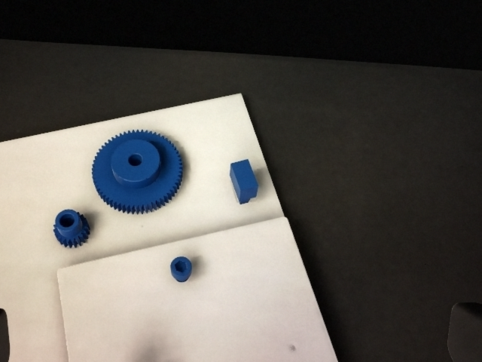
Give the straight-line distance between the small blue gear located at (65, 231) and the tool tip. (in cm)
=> 26.0
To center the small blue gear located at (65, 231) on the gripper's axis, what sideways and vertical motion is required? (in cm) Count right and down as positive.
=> -8.1, 6.6
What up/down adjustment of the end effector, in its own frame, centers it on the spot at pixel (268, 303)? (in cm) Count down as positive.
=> 10.2
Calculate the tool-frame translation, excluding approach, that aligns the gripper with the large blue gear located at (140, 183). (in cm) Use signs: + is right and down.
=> -3.5, 4.3
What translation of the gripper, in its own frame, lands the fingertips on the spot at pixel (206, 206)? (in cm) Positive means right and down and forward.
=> 0.9, 6.0, 26.8
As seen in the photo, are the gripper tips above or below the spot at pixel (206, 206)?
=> below
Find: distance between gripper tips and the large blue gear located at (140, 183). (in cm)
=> 26.9
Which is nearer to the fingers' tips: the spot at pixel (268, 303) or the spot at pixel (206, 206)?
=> spot at pixel (268, 303)
